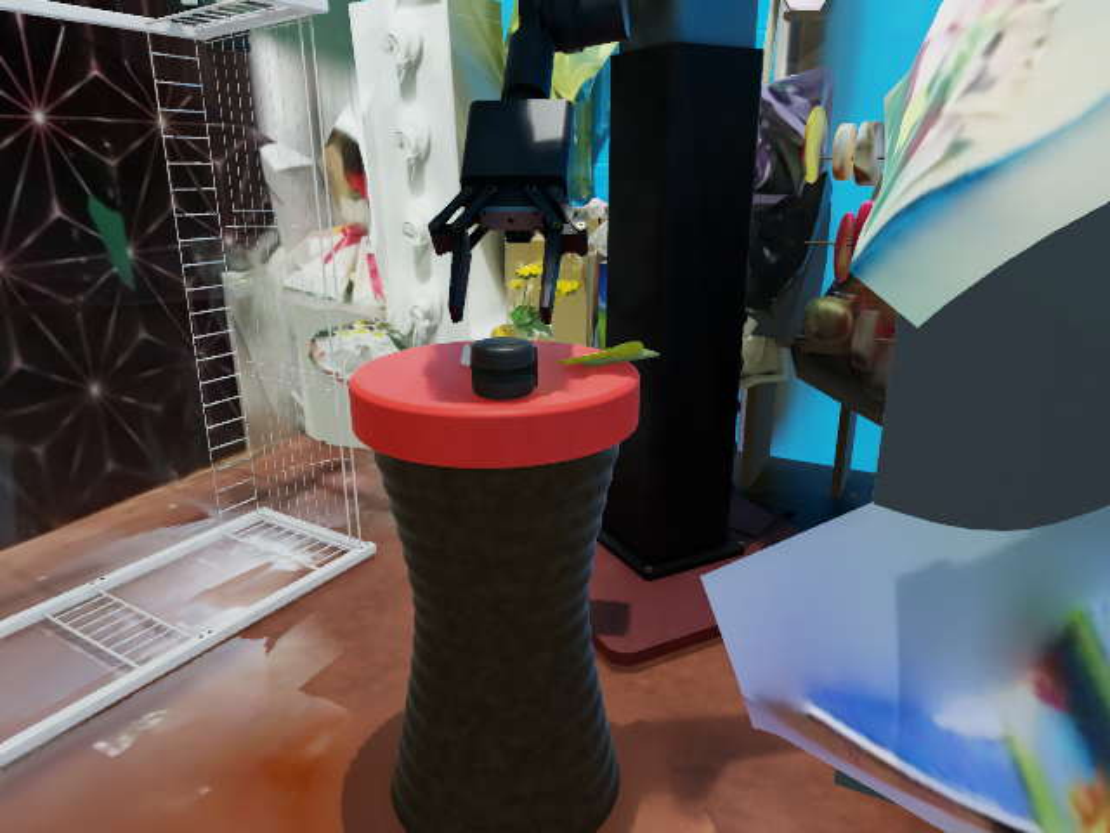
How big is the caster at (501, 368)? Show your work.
Actual span ~ 5.3 cm
Edges: (470, 368), (537, 368)
Apparent span = 537 - 470 = 67 px
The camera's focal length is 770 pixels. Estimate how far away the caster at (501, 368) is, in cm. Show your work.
Depth = focal length * actual span / apparent span = 770 * 5.3 / 67 = 60.9 cm
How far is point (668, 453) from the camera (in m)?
1.13
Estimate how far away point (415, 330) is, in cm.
179.1
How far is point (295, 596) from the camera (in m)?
1.16
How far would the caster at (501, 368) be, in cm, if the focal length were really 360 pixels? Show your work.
Depth = focal length * actual span / apparent span = 360 * 5.3 / 67 = 28.5 cm
